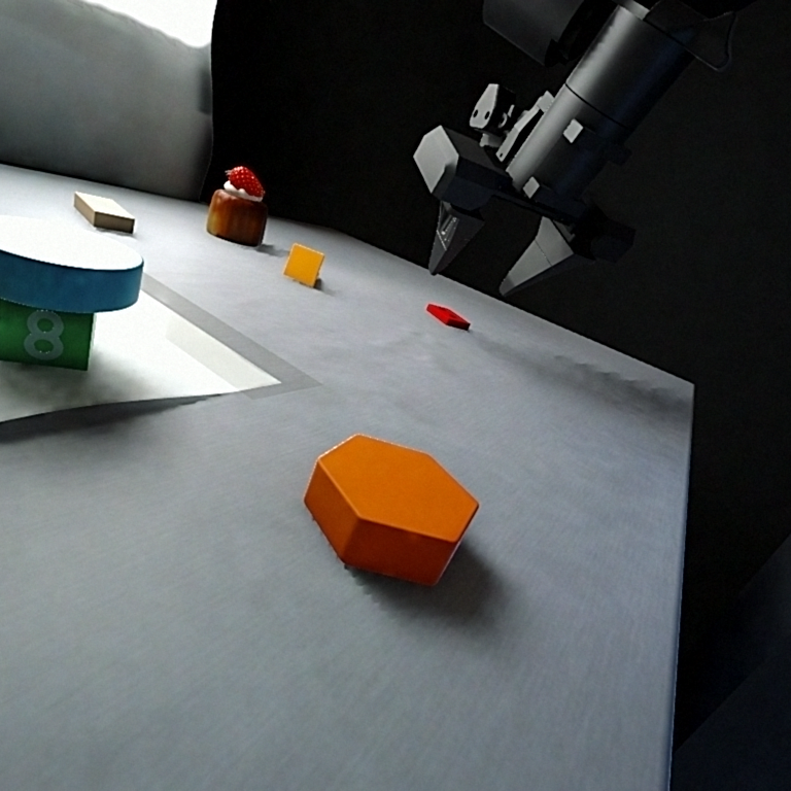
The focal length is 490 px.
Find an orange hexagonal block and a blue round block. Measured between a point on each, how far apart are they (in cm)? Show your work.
Orange hexagonal block: at (397, 507), depth ≈ 13.2 cm
Blue round block: at (28, 268), depth ≈ 13.9 cm
Offset across the image ≈ 12.2 cm
Depth offset = 13.9 - 13.2 = 0.7 cm
Total distance = √(offset across the image² + depth offset²) = √(12.2² + 0.7²) = 12.2 cm
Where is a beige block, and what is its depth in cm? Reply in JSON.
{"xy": [92, 210], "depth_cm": 35.1}
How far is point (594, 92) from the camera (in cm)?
30.8
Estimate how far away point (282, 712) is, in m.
0.090
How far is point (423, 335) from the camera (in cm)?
38.1
